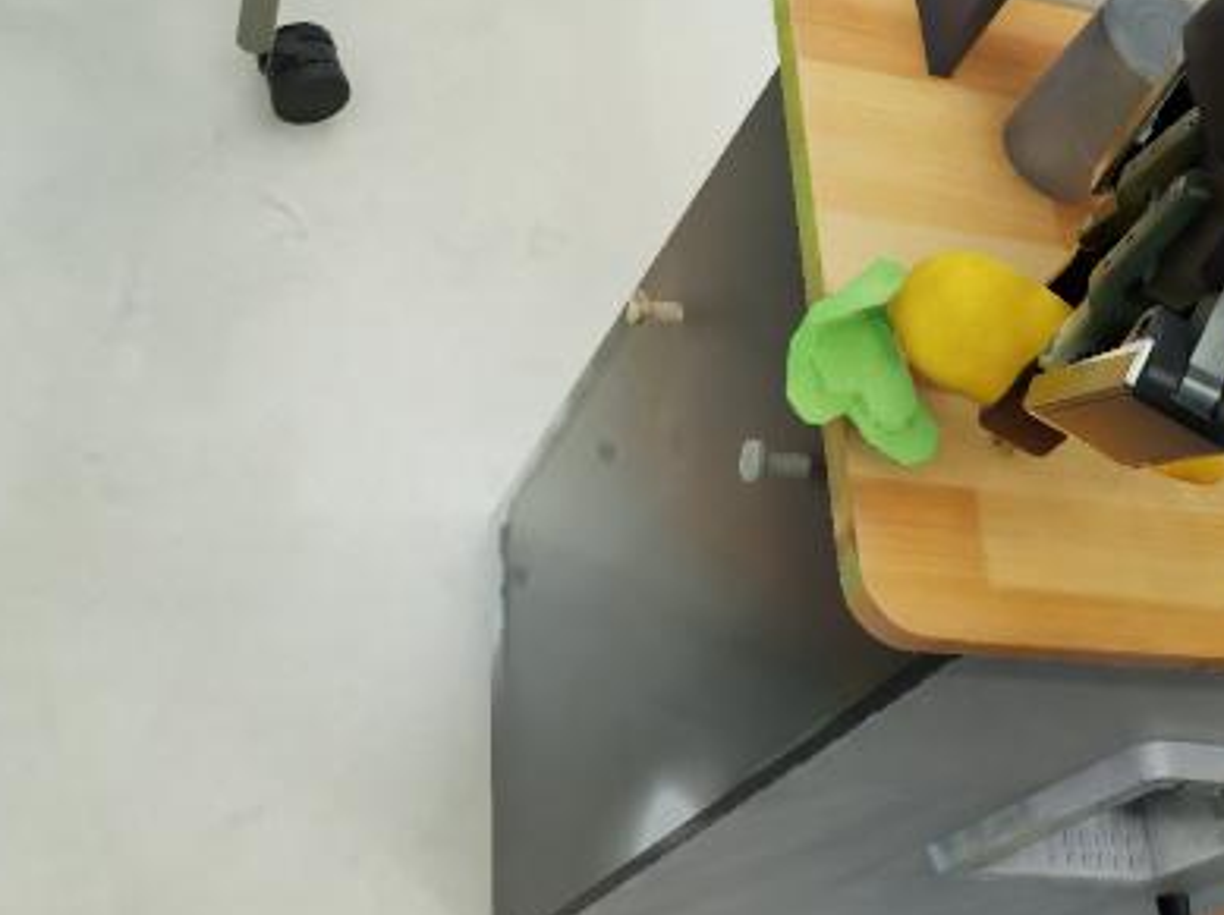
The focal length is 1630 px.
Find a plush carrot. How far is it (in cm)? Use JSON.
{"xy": [980, 328], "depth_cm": 42.9}
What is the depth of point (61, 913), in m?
0.859
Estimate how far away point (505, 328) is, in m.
1.128
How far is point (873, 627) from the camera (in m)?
0.444
